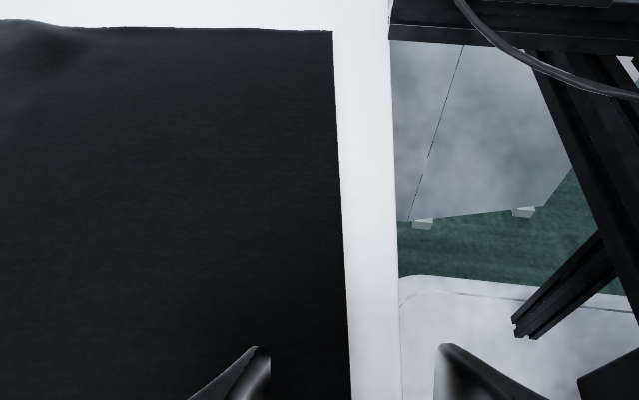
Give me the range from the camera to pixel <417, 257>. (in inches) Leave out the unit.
40.0
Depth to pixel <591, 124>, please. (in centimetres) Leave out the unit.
19.8
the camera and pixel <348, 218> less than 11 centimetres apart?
No
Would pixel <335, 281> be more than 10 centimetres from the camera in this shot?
Yes
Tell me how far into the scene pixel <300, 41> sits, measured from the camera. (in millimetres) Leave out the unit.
248
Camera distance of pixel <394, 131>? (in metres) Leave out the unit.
0.813
